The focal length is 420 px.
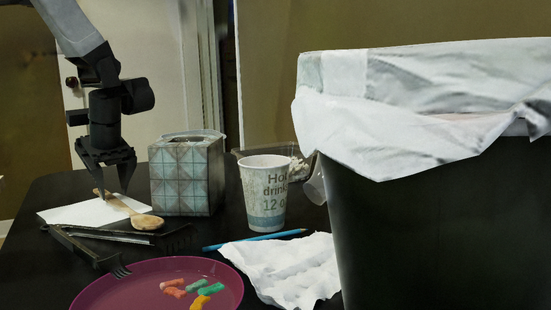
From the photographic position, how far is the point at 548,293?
0.28m

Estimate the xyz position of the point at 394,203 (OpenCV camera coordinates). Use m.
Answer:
(0.081, 0.033, 0.285)

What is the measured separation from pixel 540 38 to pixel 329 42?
1041mm

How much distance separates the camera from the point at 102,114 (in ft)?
2.53

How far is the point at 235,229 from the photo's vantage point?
0.71 meters

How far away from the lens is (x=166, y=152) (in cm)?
74.2

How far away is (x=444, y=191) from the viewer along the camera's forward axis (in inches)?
10.37

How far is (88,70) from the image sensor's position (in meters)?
0.76

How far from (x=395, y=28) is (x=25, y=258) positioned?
2.766 ft

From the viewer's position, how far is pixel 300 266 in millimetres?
549

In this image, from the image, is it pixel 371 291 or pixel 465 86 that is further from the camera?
pixel 371 291

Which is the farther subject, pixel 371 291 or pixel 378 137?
pixel 371 291

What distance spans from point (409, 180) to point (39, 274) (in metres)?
0.53

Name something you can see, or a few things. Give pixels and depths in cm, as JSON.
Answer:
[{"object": "crumpled white napkin", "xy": [299, 285], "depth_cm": 50.9}, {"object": "white bin liner", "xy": [469, 96], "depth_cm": 22.5}, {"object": "paper cup", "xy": [268, 194], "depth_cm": 66.7}, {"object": "patterned tissue box", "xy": [175, 176], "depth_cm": 74.9}]

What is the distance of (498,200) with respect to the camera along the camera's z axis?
0.840ft

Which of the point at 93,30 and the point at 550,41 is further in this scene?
the point at 93,30

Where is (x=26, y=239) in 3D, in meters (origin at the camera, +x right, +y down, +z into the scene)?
(-0.405, 0.138, 0.692)

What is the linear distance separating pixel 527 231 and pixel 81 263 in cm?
56.1
